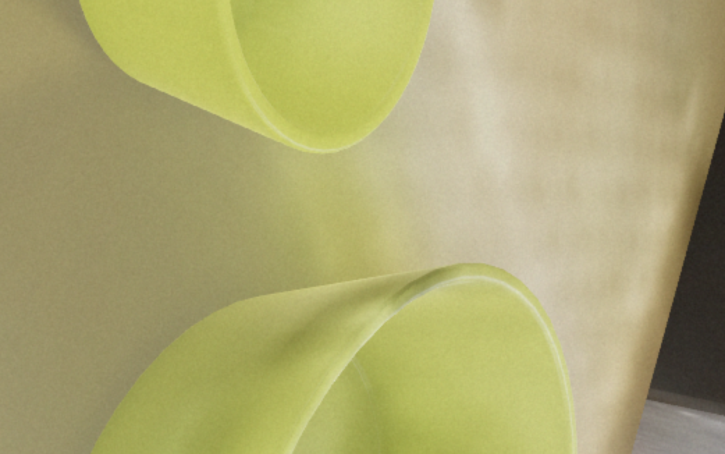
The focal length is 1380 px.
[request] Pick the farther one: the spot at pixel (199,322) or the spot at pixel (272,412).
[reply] The spot at pixel (199,322) lies farther out.
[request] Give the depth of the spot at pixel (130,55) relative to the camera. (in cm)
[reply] Close to 18.6 centimeters.
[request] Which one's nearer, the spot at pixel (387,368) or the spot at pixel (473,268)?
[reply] The closer one is the spot at pixel (473,268).
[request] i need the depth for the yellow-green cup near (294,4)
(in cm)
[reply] 21.2 centimeters.
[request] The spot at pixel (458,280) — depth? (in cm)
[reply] 21.0 centimeters, roughly.
